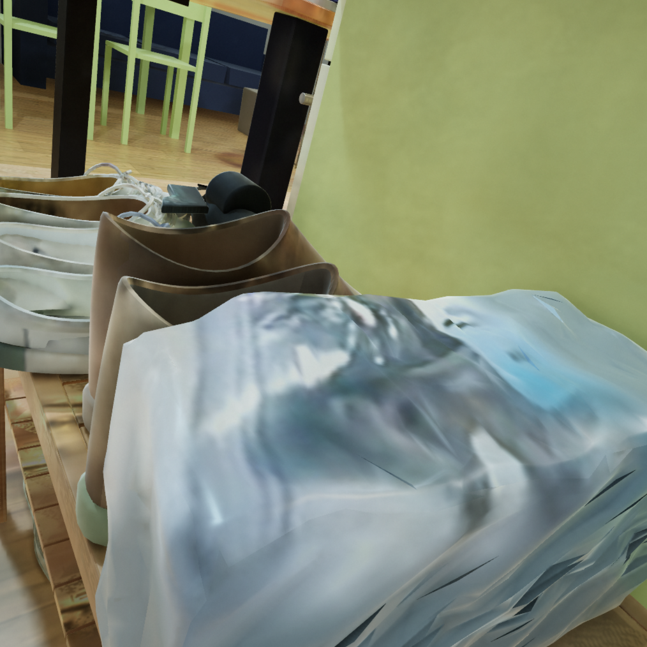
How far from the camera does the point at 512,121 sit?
37.5 centimetres

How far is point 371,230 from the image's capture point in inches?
19.63

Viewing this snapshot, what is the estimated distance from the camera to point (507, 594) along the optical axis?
0.185m

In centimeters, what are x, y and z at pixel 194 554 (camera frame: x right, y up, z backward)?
(-2.5, -4.5, -10.1)

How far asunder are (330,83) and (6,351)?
1.288ft

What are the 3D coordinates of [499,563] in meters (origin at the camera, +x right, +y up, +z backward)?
(0.055, -0.075, -0.161)

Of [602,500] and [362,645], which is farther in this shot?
[602,500]

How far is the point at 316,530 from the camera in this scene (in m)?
0.115

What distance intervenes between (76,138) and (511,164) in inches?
60.81

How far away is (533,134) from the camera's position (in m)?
0.363

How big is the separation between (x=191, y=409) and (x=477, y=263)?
322 millimetres

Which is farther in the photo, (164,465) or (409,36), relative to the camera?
(409,36)

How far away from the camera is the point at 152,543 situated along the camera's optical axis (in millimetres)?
134

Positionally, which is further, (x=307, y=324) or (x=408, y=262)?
(x=408, y=262)

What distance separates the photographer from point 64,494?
0.971ft

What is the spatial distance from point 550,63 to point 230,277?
265 mm

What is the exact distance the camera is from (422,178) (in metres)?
0.444
